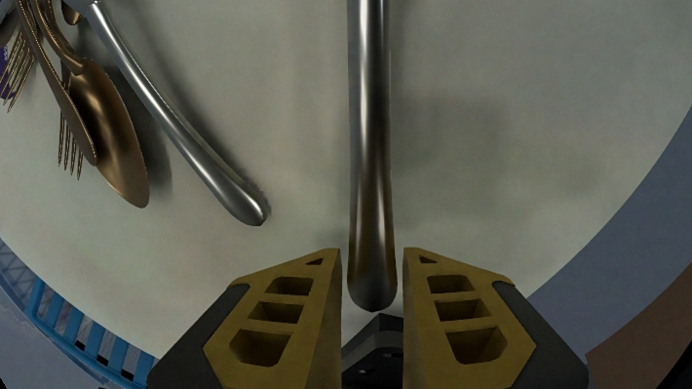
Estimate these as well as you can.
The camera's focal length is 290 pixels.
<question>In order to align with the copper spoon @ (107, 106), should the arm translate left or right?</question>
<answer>left</answer>
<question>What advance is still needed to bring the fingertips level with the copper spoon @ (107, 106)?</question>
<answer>~2.4 centimetres</answer>
